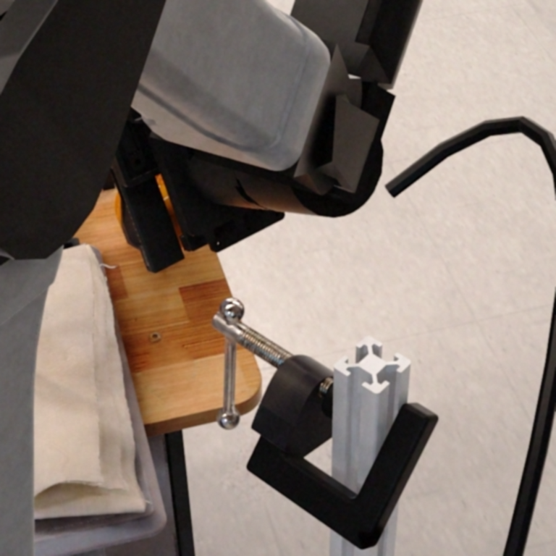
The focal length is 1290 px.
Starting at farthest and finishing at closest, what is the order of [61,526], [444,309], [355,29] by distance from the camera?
[444,309], [61,526], [355,29]

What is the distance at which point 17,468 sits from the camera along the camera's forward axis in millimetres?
390

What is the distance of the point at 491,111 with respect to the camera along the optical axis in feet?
5.892

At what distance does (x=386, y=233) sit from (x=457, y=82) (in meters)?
0.339

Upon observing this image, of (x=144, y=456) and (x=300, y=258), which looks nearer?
(x=144, y=456)

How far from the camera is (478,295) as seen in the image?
1537 millimetres

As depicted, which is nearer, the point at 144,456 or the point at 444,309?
the point at 144,456

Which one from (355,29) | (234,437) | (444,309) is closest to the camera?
(355,29)

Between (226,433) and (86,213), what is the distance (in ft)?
3.514

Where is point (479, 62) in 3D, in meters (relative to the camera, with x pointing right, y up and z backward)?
(0.293, 0.313, -1.880)

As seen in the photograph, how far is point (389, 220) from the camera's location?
1.636 m

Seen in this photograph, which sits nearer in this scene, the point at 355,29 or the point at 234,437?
the point at 355,29

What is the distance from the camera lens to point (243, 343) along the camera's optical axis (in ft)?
1.632

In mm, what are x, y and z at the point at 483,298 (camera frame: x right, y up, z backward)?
(243, -24, -1534)

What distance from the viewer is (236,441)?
4.542 feet

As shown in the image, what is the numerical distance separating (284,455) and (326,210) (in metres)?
0.163

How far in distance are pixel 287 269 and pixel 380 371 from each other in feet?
3.689

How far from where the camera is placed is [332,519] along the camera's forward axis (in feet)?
1.556

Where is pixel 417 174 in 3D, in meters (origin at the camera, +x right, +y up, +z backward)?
(0.030, 0.022, -0.281)

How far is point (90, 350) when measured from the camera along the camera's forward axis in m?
0.714

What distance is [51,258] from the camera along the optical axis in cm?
35.2

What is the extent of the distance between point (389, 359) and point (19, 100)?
1196 millimetres

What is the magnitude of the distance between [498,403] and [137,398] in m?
0.758
